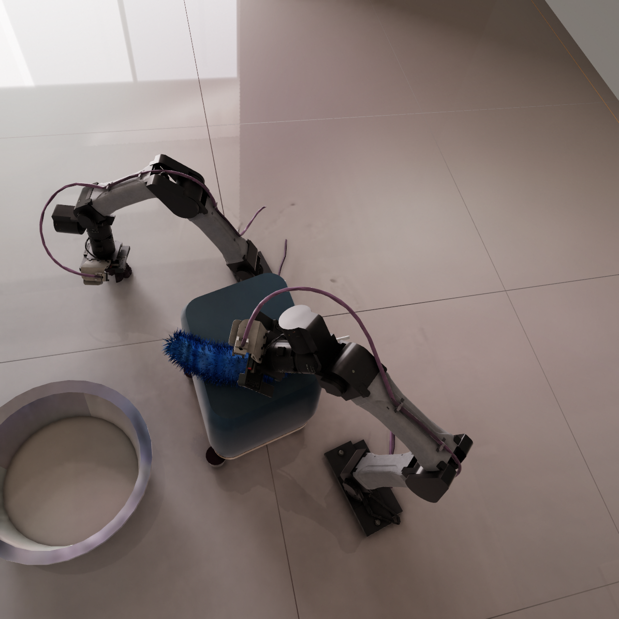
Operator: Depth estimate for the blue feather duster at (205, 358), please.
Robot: about 101cm
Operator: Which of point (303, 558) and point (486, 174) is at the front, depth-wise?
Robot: point (303, 558)
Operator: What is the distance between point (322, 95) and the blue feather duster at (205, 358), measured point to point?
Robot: about 134cm
